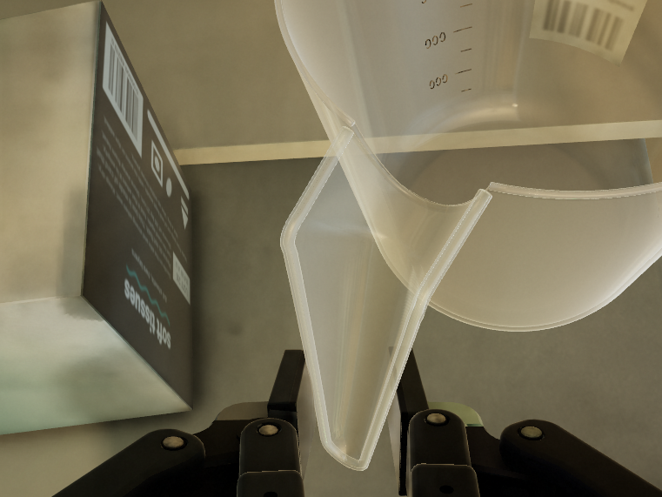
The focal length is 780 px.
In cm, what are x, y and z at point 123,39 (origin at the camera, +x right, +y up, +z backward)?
(-10.5, 10.6, -39.6)

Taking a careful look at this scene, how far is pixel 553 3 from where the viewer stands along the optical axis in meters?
0.265

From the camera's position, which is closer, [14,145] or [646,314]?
[14,145]

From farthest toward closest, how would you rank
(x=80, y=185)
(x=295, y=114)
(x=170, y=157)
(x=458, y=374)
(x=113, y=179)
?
1. (x=295, y=114)
2. (x=170, y=157)
3. (x=458, y=374)
4. (x=113, y=179)
5. (x=80, y=185)

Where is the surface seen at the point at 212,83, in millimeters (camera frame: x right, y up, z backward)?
(-57, 79, -376)

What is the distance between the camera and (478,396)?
11.87 inches

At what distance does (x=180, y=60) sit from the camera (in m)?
0.385

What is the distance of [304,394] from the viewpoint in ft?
0.622

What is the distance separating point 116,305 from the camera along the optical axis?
236 millimetres

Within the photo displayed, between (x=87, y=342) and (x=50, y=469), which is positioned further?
(x=50, y=469)

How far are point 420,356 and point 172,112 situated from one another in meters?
0.164

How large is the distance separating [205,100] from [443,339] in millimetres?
160

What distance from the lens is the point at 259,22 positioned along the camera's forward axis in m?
0.390

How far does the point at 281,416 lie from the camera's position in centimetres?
17.4

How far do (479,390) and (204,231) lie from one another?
13.9 centimetres

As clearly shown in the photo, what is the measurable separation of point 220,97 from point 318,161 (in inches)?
2.24

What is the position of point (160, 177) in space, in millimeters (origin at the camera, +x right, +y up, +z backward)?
(-67, 28, -308)

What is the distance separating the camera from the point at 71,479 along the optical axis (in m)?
0.305

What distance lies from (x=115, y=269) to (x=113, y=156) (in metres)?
0.038

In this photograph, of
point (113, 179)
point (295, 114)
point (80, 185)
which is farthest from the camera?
point (295, 114)

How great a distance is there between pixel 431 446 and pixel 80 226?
0.120m

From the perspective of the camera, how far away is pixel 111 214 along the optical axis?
24.3cm

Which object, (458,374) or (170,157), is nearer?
(458,374)
